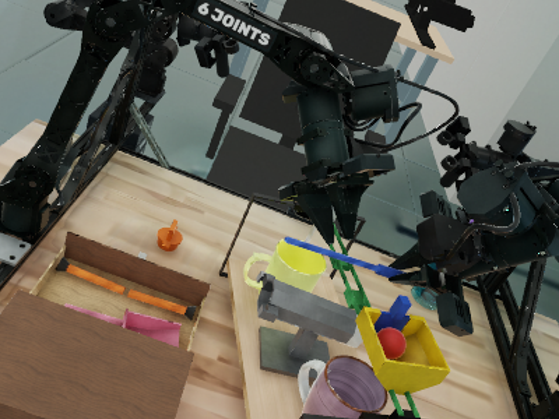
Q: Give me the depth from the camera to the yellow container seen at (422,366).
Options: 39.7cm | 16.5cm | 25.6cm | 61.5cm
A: 61.5cm
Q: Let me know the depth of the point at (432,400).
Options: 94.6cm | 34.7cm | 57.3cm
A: 94.6cm
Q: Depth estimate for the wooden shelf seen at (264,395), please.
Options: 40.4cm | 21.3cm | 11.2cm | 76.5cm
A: 76.5cm
